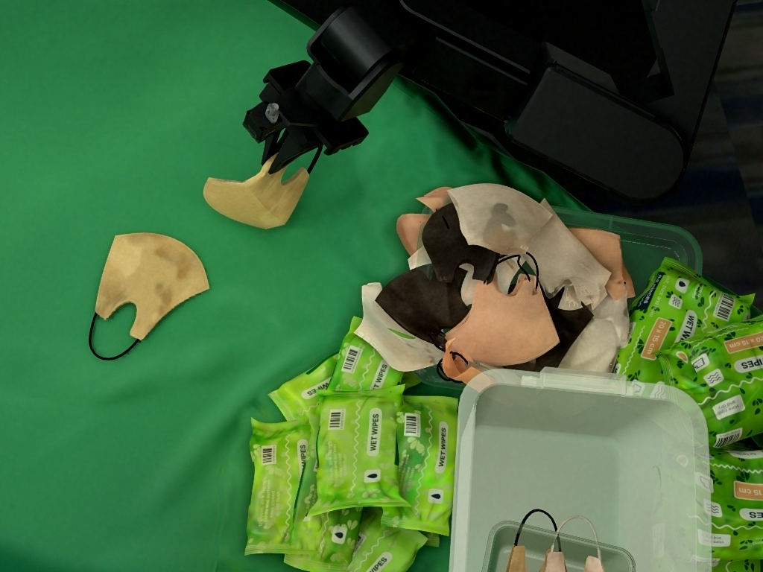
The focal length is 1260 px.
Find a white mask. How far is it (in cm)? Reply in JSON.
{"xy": [565, 251], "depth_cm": 141.1}
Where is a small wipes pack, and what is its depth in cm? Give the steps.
Pixel: (273, 505)
Edges: (279, 422), (282, 553)
Size in pixels = √((282 − 279)² + (553 − 422)²) = 131 px
Real size ≈ 14.1 cm
Depth = focal length × real size / size in pixels = 1260 × 14.1 / 131 = 135.6 cm
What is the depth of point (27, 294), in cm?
136.6
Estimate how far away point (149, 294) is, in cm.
137.0
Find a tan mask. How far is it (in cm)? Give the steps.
Pixel: (140, 274)
Edges: (93, 315), (184, 244)
Size in pixels = √((184 − 93)² + (315 − 244)²) = 115 px
Real size ≈ 12.5 cm
Depth = focal length × real size / size in pixels = 1260 × 12.5 / 115 = 137.0 cm
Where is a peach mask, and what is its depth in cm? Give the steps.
Pixel: (527, 333)
Edges: (453, 327), (544, 301)
Size in pixels = √((544 − 453)² + (327 − 301)²) = 95 px
Real size ≈ 10.4 cm
Depth = focal length × real size / size in pixels = 1260 × 10.4 / 95 = 137.9 cm
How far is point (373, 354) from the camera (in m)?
1.337
